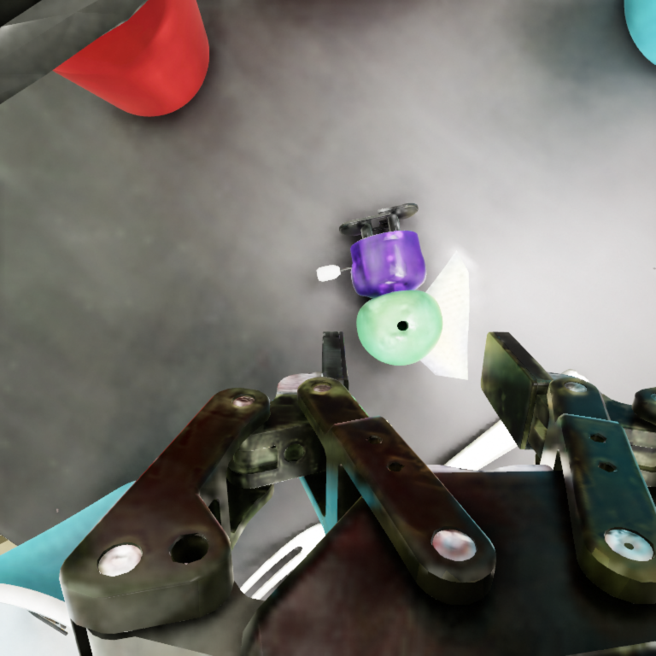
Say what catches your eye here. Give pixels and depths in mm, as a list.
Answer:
- doll (393, 276): 194 mm

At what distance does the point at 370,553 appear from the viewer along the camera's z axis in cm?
7.8

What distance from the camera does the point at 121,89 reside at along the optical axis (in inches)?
6.86

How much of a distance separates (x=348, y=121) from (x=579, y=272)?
0.12m

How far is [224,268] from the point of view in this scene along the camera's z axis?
8.61 inches

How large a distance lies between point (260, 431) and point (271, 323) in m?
0.11

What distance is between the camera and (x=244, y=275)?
0.22 m

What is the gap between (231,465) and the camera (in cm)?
12.0

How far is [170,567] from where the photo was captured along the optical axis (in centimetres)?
7.2

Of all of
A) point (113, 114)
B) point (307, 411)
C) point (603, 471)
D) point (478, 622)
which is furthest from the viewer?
point (113, 114)

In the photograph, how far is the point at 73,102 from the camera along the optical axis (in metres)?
0.22

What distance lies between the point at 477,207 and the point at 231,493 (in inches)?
6.21

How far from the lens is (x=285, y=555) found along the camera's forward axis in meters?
0.23

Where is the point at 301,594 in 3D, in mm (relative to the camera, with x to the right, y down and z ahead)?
(-4, 38, 71)

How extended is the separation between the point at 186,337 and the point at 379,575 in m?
0.17

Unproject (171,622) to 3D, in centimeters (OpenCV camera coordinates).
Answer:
(-2.3, 4.3, 7.3)

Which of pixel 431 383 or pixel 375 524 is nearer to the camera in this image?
pixel 375 524

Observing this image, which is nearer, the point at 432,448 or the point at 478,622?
the point at 478,622
